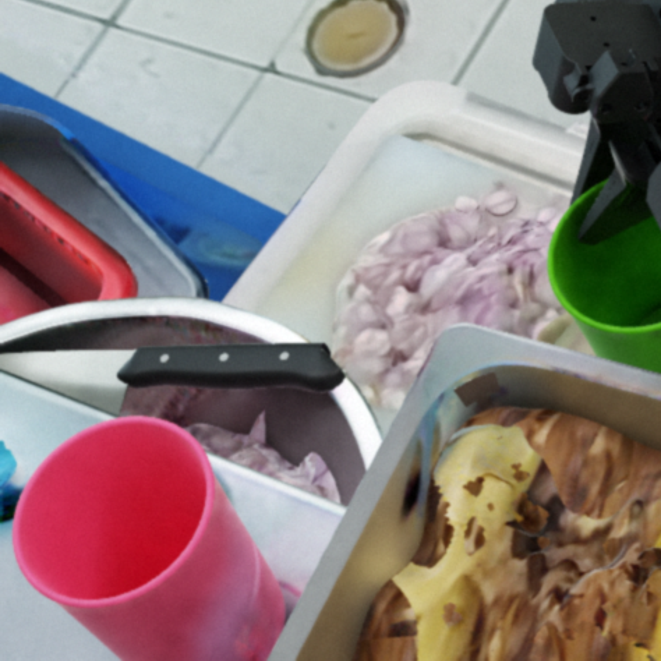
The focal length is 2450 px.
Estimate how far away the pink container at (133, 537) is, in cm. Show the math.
True span ~ 8.4 cm
Edge pixels: (62, 607), (235, 510)
Span in pixels = sqrt((235 - 62)**2 + (607 - 510)**2) = 198 px
Depth = focal length * true span / span in pixels = 2450 * 8.4 / 198 = 103.9 cm
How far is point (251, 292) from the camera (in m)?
1.458
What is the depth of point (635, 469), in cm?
100.8
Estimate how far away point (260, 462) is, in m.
1.302
